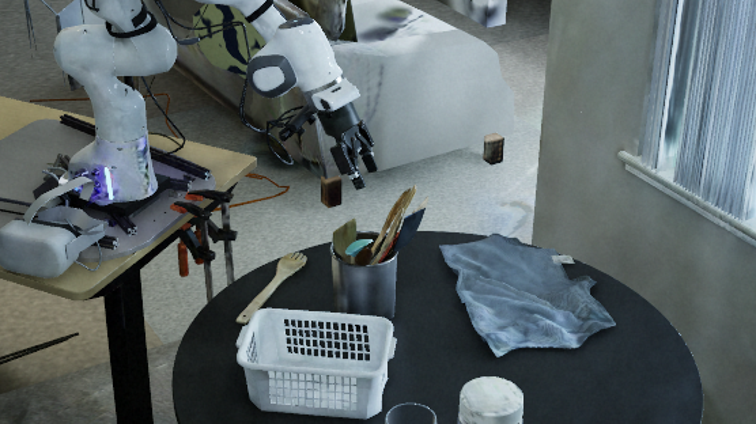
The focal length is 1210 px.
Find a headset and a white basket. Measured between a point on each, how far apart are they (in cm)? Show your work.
Headset: at (44, 241), depth ≈ 244.5 cm
White basket: at (356, 393), depth ≈ 225.6 cm
Difference across the image ≈ 69.8 cm
Depth difference = 244.5 - 225.6 = 18.9 cm
Straight-line distance = √(difference across the image² + depth difference²) = √(69.8² + 18.9²) = 72.3 cm
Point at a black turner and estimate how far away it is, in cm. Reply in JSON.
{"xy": [403, 241], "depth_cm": 245.2}
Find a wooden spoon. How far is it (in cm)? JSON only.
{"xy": [397, 205], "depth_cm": 252.3}
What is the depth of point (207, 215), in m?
2.682
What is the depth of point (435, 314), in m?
2.606
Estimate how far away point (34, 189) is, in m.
2.797
